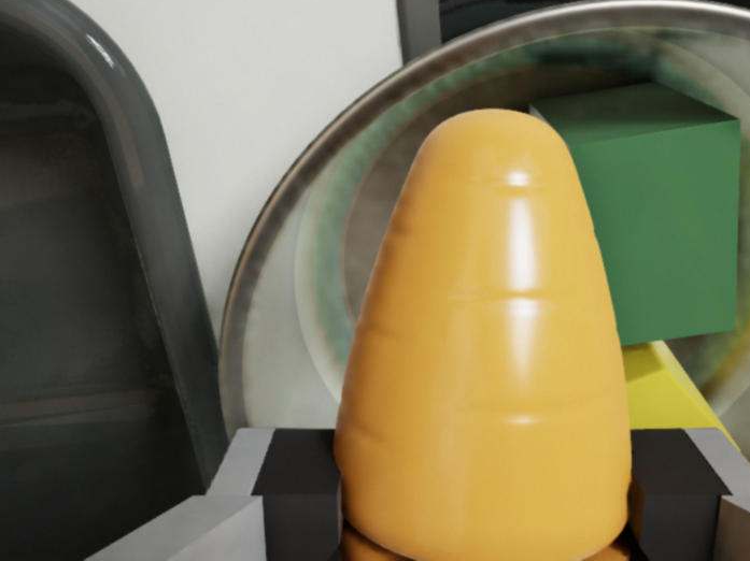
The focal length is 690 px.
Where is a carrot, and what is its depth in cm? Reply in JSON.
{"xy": [503, 350], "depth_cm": 6.9}
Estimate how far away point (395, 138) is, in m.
0.145
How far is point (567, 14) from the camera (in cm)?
8.8
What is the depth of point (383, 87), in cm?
9.1
